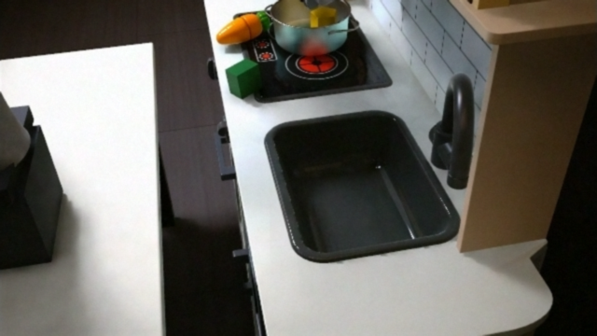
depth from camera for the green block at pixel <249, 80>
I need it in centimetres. 84.9 cm.
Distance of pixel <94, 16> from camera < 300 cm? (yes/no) Yes.
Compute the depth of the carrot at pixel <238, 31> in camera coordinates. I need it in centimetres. 95.0 cm.
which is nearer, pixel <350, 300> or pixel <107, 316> Pixel <350, 300>.
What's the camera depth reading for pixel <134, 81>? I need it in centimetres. 112.9 cm.
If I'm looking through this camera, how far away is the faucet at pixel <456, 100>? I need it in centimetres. 59.7 cm.
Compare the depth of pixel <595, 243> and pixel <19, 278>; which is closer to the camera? Pixel <19, 278>.
